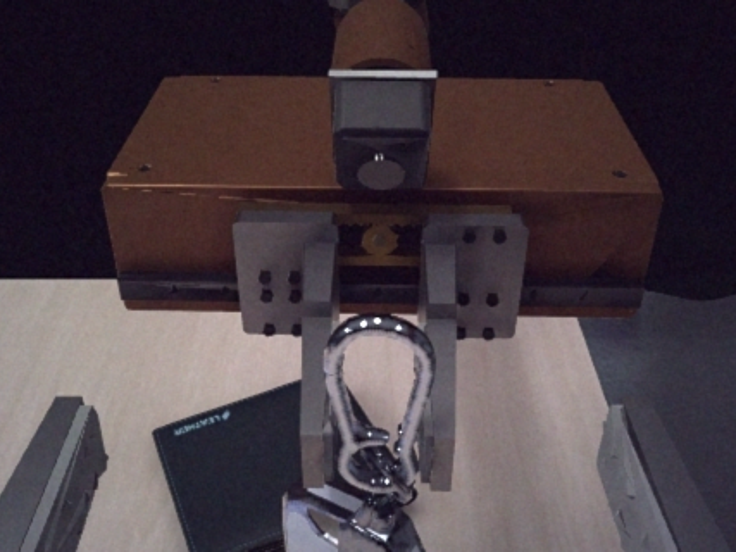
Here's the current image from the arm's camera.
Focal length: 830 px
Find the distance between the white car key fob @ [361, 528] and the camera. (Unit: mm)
189 millimetres
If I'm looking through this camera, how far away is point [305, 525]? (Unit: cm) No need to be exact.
20 centimetres
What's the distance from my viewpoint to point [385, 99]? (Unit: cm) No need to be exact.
21 centimetres
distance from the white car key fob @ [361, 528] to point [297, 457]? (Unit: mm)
242 millimetres
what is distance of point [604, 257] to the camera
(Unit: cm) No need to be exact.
24 centimetres
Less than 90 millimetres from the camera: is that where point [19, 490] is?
No
